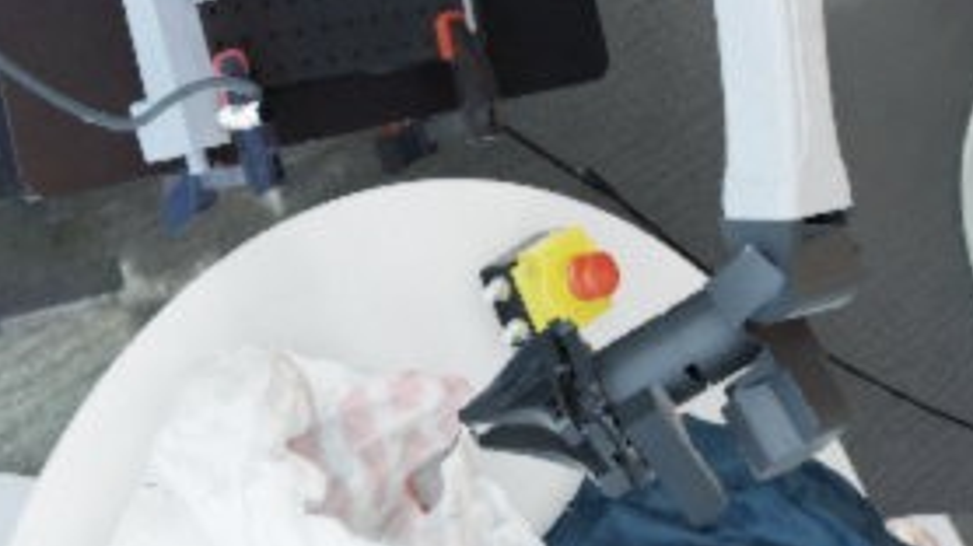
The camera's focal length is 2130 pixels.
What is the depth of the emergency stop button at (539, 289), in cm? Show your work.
Real size ≈ 10.6 cm
Edge pixels: (493, 311), (612, 257)
Apparent size = √((612 - 493)² + (311 - 257)²) = 131 px
Depth = focal length × real size / apparent size = 2130 × 10.6 / 131 = 172.4 cm
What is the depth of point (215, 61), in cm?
156.1
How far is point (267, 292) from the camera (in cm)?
156.5
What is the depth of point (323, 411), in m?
1.488
